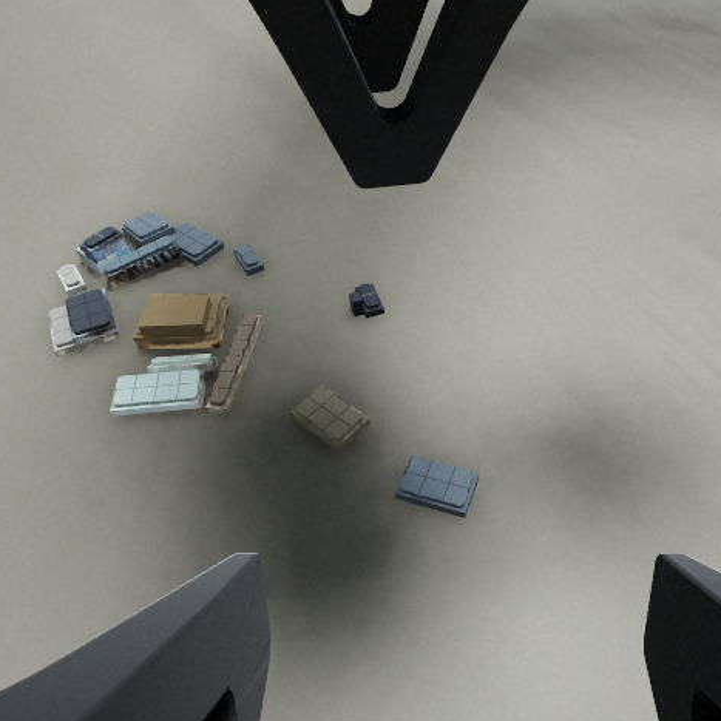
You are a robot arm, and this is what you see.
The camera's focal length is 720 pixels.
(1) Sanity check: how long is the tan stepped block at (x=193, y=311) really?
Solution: about 2.6 centimetres
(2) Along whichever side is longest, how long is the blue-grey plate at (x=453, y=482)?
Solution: about 2.4 centimetres
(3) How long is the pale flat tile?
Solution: about 3.2 centimetres
